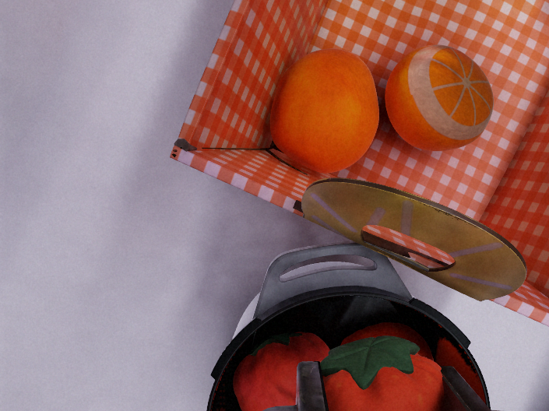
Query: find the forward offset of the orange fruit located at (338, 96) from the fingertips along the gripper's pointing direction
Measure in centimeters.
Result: Around 6.9 centimeters.
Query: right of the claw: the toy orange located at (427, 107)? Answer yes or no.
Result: Yes.
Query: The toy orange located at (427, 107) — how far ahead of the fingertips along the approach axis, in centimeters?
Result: Around 6.7 centimeters.
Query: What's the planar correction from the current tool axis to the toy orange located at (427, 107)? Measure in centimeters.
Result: Right by 3.4 centimeters and up by 9.9 centimeters.
